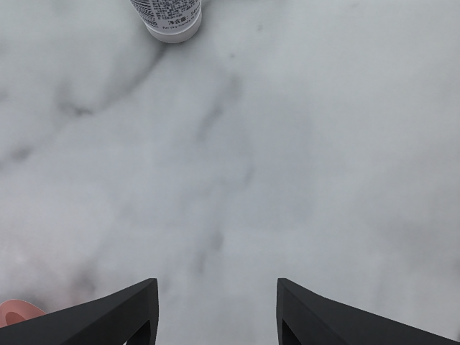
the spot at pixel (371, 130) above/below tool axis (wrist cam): 3.2 cm up.
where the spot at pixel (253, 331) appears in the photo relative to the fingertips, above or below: Below.
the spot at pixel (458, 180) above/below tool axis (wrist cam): 0.7 cm up.
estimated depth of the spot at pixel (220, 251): 24.1 cm.
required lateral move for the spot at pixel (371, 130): Right.
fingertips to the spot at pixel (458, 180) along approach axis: 10.4 cm.
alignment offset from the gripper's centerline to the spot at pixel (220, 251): 0.1 cm left; 3.0 cm down.
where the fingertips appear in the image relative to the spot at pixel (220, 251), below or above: Below.
